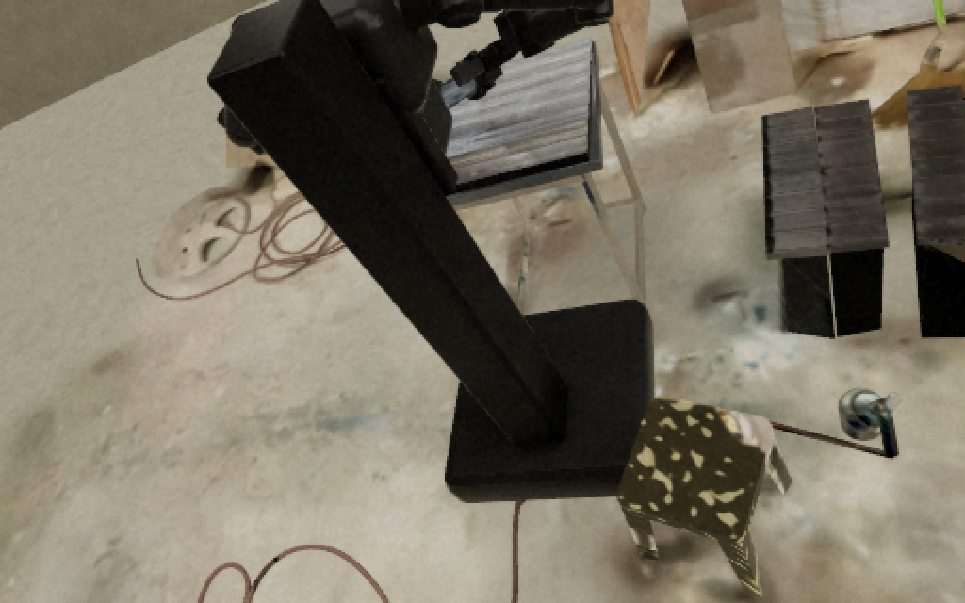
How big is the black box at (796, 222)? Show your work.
Real size ~ 61.5 cm
Edge pixels: (791, 111), (802, 333)
Apparent size = sqrt((802 - 791)**2 + (333 - 111)**2) = 222 px
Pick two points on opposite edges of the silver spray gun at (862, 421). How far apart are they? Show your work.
Real size ~ 13.0 cm
Edge pixels: (841, 420), (895, 424)
Apparent size = sqrt((895 - 841)**2 + (424 - 420)**2) = 54 px
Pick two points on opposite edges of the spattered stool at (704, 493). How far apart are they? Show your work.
Real size ~ 27.5 cm
Edge pixels: (623, 473), (755, 506)
Apparent size = sqrt((755 - 623)**2 + (506 - 473)**2) = 136 px
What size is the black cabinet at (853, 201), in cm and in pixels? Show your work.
Real size ~ 62.2 cm
Edge pixels: (843, 102), (867, 331)
Apparent size = sqrt((867 - 843)**2 + (331 - 102)**2) = 230 px
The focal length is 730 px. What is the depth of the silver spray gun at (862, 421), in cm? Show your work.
Distance = focal length * real size / apparent size = 730 * 13.0 / 54 = 175.7 cm
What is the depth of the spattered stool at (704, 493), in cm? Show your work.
Distance = focal length * real size / apparent size = 730 * 27.5 / 136 = 147.6 cm
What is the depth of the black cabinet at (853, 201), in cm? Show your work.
Distance = focal length * real size / apparent size = 730 * 62.2 / 230 = 197.4 cm
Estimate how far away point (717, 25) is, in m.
2.475
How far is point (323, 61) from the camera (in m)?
1.119
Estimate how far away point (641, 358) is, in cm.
198.0
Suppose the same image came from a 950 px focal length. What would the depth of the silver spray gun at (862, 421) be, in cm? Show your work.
Distance = focal length * real size / apparent size = 950 * 13.0 / 54 = 228.7 cm
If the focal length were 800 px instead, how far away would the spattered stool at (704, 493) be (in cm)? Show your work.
Distance = focal length * real size / apparent size = 800 * 27.5 / 136 = 161.8 cm
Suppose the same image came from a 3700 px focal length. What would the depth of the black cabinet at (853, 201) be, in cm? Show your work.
Distance = focal length * real size / apparent size = 3700 * 62.2 / 230 = 1000.6 cm
